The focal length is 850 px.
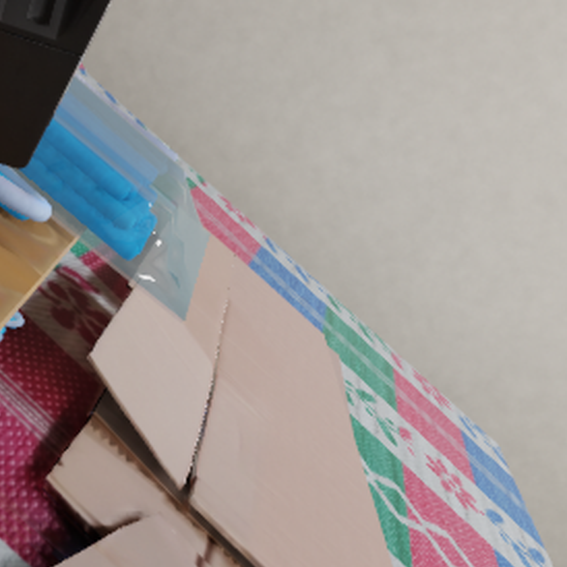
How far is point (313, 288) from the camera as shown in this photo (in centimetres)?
175.5

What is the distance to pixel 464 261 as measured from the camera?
186.6 centimetres

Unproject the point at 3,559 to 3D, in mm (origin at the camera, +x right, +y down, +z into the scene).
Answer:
(-173, 169, 519)

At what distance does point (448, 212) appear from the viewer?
1840 millimetres

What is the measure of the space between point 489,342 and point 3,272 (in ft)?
5.862

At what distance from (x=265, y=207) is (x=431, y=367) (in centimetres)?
49.4

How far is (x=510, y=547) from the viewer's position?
54.64 inches

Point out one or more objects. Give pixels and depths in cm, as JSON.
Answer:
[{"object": "flattened cardboard box", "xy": [216, 541], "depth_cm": 72.0}]

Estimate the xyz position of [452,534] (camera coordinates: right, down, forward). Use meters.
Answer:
(0.218, 0.333, 1.224)

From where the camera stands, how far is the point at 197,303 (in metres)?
1.089

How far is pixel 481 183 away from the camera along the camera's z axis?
1.821m

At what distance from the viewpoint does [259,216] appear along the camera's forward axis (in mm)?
1857

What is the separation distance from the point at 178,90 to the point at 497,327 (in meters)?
0.839

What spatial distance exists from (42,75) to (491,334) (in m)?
1.795

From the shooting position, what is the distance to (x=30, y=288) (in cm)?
20.0
